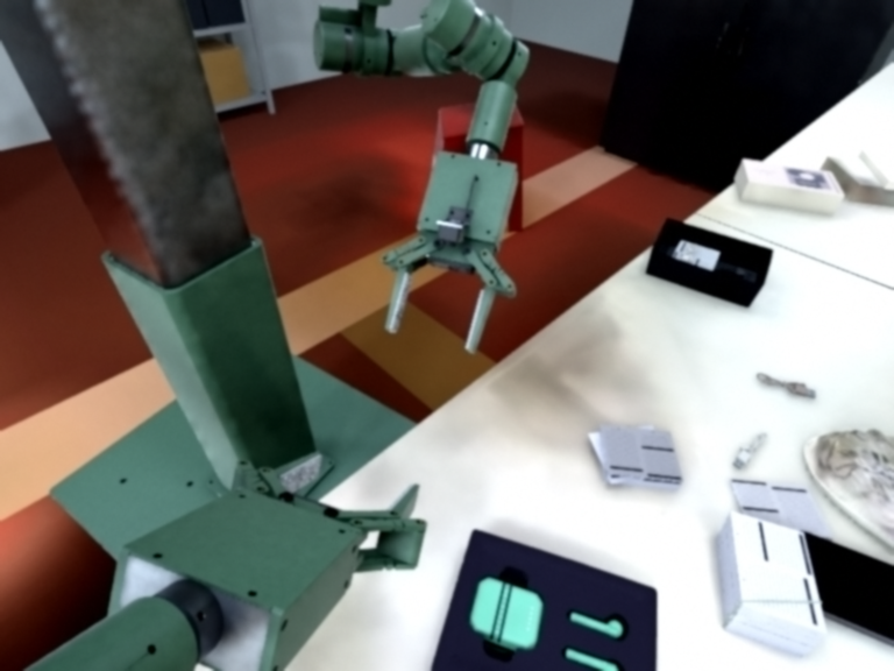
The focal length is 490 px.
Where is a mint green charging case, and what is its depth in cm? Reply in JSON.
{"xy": [504, 614], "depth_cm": 39.8}
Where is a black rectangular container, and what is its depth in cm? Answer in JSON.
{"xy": [742, 288], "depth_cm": 75.8}
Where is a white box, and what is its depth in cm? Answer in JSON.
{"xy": [772, 177], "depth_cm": 102.0}
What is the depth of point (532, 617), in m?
0.397
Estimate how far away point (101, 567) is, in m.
1.169
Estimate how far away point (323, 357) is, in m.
1.698
